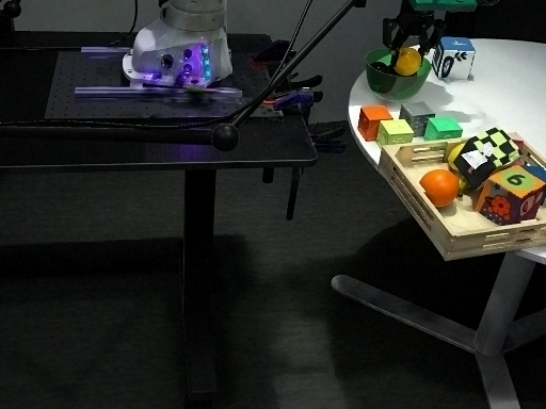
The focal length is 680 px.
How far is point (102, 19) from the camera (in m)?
2.386
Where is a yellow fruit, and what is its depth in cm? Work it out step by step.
Position in the image: (408, 63)
Opposite edges: (404, 75), (413, 47)
Size in pixels = sqrt((413 - 404)^2 + (75 - 47)^2) = 29 px
Actual size ≈ 6.2 cm
Depth = focal length * actual size / size in pixels = 680 * 6.2 / 29 = 145.4 cm
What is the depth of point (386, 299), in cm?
207.7
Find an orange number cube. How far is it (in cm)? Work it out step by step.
Position in the image: (503, 189)
Opposite edges: (485, 183), (537, 209)
Size in pixels = sqrt((537 - 485)^2 + (209 - 183)^2) = 58 px
Actual size ≈ 10.8 cm
Depth = focal length * actual size / size in pixels = 680 * 10.8 / 58 = 126.6 cm
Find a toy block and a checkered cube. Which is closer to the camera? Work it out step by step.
Toy block: pixel (452, 64), depth ≈ 166.0 cm
Checkered cube: pixel (477, 164), depth ≈ 119.4 cm
Compare the depths: 119.4 < 166.0
Answer: checkered cube
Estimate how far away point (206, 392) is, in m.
1.632
